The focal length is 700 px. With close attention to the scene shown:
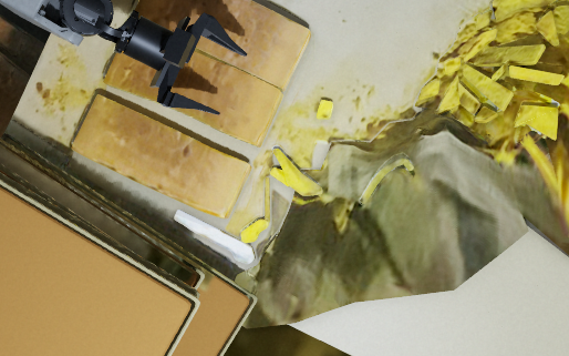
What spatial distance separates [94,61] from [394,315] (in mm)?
631

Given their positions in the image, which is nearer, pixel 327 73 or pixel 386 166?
pixel 386 166

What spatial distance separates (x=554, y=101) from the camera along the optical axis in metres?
1.018

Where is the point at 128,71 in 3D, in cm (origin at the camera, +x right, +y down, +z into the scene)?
(-24.4, -16.7, 109.1)

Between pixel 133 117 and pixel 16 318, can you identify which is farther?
pixel 133 117

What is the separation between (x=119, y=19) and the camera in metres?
1.141

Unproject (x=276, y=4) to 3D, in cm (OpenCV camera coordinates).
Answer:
(-1.3, -27.8, 112.7)

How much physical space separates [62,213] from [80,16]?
0.835 feet

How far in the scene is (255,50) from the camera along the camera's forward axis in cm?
108.6

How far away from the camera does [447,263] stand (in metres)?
1.035

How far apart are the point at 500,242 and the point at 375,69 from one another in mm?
325

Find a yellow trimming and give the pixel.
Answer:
(295, 176)

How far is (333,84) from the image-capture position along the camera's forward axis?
111.5 centimetres

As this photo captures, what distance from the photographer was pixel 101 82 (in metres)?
1.137

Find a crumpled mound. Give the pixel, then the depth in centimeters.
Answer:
(409, 185), 102.5 centimeters

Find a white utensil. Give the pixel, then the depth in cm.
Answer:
(183,217), 111.1 cm

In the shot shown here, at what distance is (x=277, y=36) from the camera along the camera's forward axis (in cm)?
108.7

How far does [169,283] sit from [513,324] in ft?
1.806

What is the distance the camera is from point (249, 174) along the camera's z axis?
111.5 cm
